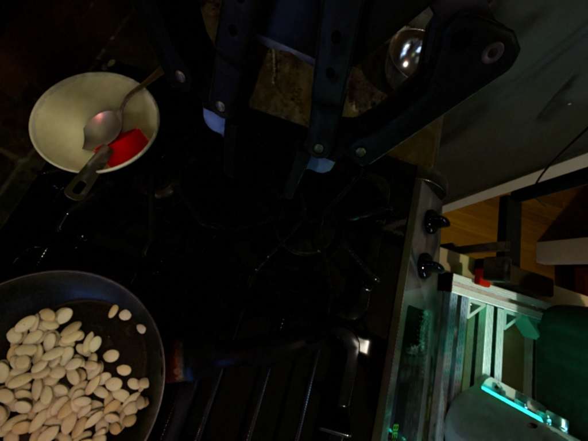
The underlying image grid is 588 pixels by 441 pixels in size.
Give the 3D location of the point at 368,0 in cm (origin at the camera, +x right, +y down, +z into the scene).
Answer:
(2.2, -6.5, 6.3)

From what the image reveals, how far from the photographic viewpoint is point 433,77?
71 mm

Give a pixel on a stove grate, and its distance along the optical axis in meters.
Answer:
(50, 208), 0.271 meters

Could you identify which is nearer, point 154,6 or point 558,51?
point 154,6

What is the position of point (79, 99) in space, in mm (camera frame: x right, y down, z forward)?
(-232, -131, 229)

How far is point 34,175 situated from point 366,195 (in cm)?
50.7

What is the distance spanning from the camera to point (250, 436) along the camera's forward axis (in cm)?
22.2

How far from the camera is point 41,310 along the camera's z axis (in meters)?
0.22

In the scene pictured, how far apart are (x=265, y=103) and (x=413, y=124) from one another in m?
0.36

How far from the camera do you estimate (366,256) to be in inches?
12.18

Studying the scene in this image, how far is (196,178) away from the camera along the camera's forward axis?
33.2 cm

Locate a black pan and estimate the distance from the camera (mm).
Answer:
[180, 367], 199 mm

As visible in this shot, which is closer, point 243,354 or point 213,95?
point 213,95

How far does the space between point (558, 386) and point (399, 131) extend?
58.4 centimetres

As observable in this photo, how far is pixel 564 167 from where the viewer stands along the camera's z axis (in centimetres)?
65.1

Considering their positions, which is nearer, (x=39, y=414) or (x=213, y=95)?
(x=213, y=95)

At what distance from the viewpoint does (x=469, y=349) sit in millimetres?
412

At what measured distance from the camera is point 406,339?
12.75 inches

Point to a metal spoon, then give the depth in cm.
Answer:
(110, 121), 24.4 cm

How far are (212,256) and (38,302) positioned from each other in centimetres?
17.0
